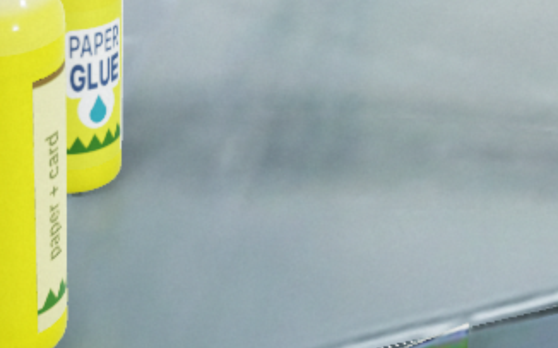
Q1. How far back from the lens is the spot at (9, 278)? Reply in plain English.
A1. Roughly 26.3 cm from the viewpoint.

Q2. How far back from the lens is the spot at (28, 187)? Reply in plain English.
A2. Roughly 25.4 cm from the viewpoint.

Q3. How far back from the lens is the spot at (2, 136)? Reply in plain English.
A3. Roughly 24.5 cm from the viewpoint.

Q4. How far back from the lens is the spot at (14, 225)? Reply in plain English.
A4. Roughly 25.6 cm from the viewpoint.

Q5. Please compute the straight-line distance between the spot at (28, 187) and the spot at (14, 225). Reply in plain English.
A5. roughly 0.9 cm

Q6. Give the 3D distance separating the spot at (2, 136) and the spot at (9, 278). Reply in plain English.
A6. approx 3.6 cm

